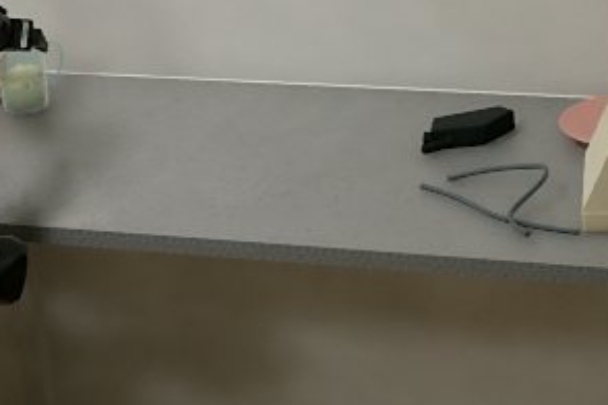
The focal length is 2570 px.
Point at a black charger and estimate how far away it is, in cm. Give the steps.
Position in the image: (443, 127)
Endpoints: (422, 137), (514, 121)
Span in the image = sqrt((514 - 422)**2 + (137 - 121)**2) = 93 px
Real span ~ 14.1 cm
Distance = focal length * real span / span in the image = 2570 * 14.1 / 93 = 389.6 cm
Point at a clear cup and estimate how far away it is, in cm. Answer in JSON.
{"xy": [15, 85], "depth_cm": 393.5}
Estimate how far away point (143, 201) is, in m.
3.602
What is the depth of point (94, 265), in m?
4.246
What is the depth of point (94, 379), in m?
4.341
